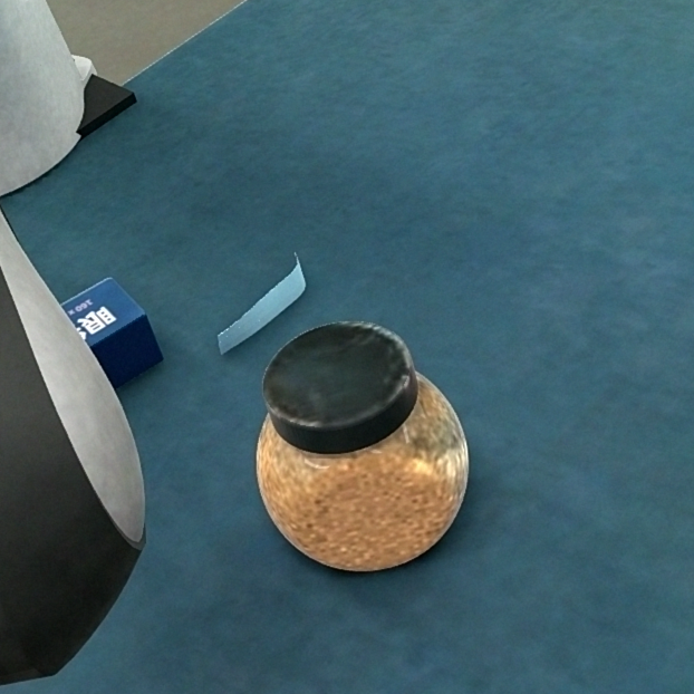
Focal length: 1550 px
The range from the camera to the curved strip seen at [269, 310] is 830 mm.
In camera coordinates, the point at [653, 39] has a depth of 956 mm.
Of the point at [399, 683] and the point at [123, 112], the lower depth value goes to the point at [399, 683].
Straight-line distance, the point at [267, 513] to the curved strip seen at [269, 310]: 139 mm.
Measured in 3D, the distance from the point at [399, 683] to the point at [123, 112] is 505 mm.
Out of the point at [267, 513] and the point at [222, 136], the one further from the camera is the point at [222, 136].
